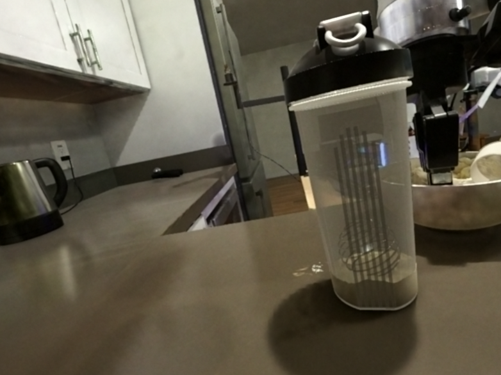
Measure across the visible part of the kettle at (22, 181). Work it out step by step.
Real size ≈ 14.6 cm
Edges: (17, 161), (31, 217)
Size in pixels = sqrt((31 - 17)^2 + (217 - 161)^2) = 58 px
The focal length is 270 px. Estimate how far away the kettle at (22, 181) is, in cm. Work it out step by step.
Depth = focal length * real size / size in pixels = 270 * 14.6 / 58 = 68.0 cm
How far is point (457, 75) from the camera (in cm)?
27.7
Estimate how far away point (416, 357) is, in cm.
17.3
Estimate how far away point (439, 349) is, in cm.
17.5
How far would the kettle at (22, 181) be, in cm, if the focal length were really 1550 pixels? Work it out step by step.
Depth = focal length * real size / size in pixels = 1550 * 14.6 / 58 = 390.2 cm
